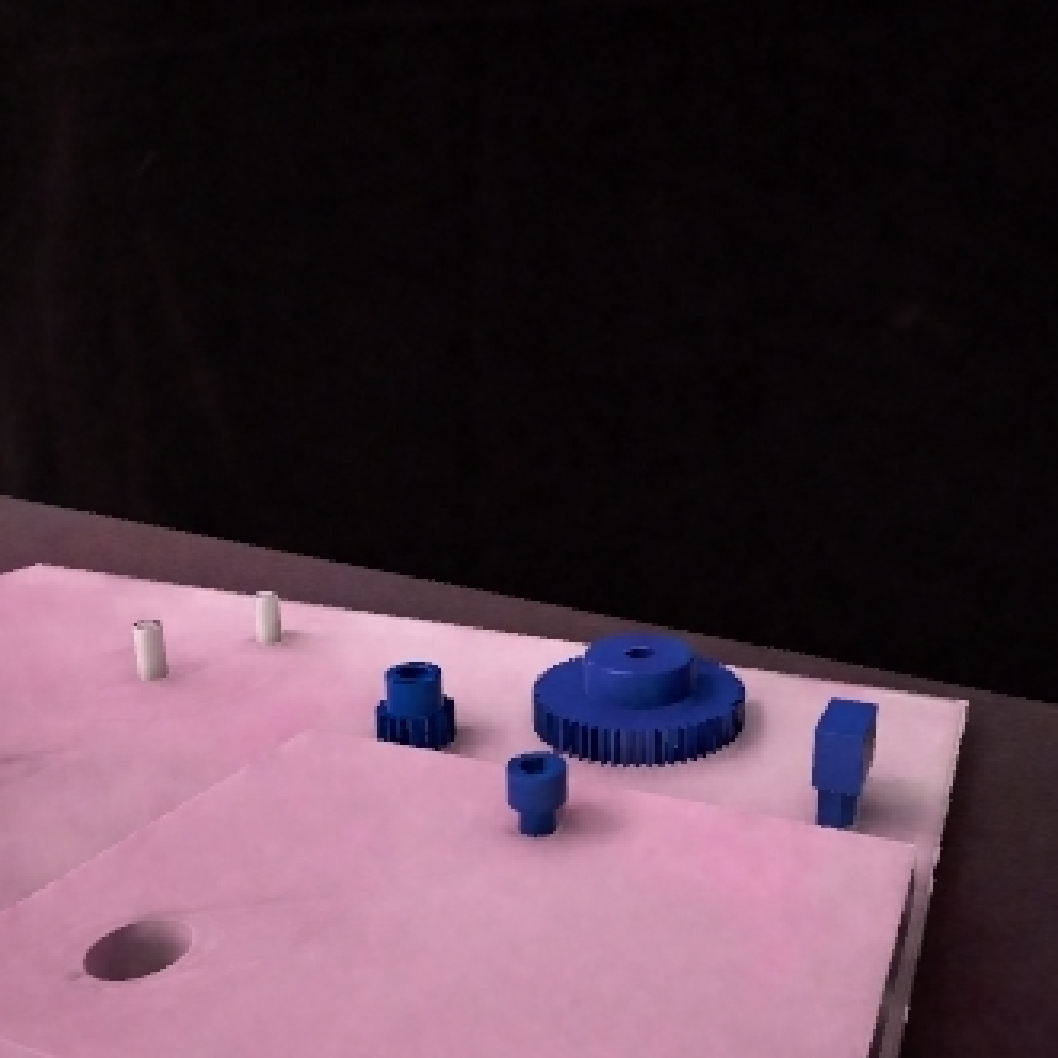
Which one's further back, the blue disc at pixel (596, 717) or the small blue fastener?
the blue disc
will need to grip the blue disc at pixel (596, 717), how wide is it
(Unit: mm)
59 millimetres
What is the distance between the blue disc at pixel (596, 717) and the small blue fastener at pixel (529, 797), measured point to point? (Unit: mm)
70 millimetres
